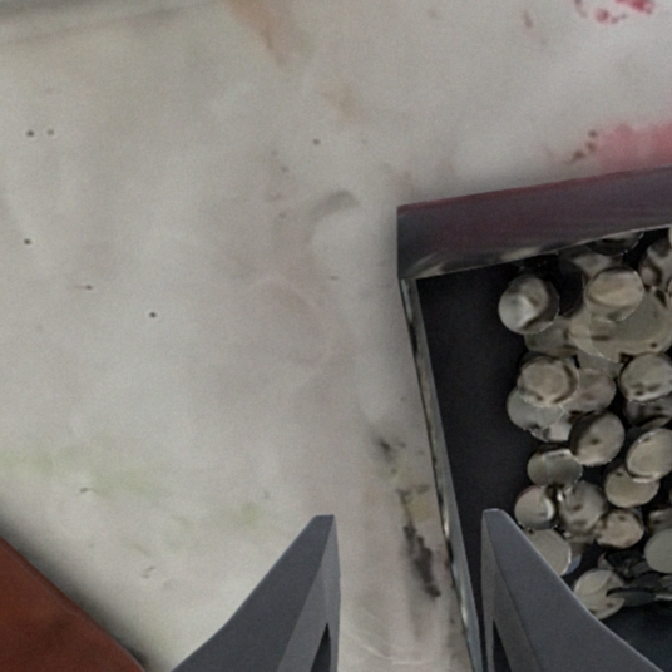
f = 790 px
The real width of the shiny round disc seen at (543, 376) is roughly 14 mm.
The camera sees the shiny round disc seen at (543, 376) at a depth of 174 mm.
